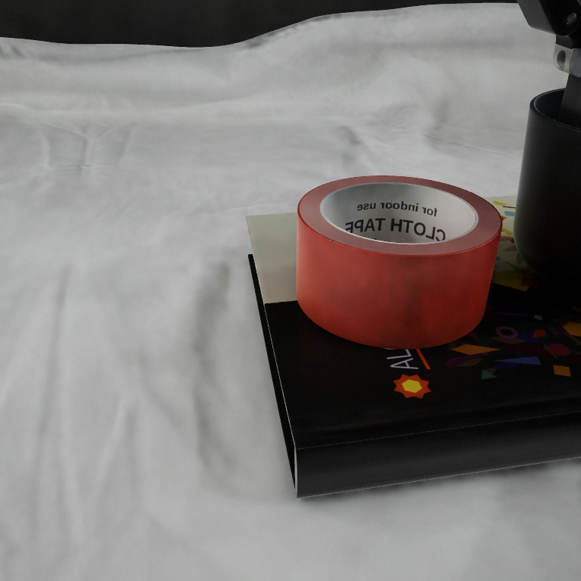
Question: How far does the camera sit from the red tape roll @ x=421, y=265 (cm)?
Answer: The red tape roll @ x=421, y=265 sits about 24.1cm away.

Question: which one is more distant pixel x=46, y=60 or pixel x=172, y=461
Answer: Pixel x=46, y=60 is further.

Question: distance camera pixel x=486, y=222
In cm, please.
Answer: That's 26.8cm.

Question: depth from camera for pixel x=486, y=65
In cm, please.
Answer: About 73.0cm.

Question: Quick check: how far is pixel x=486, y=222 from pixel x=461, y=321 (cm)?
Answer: approx 4.8cm

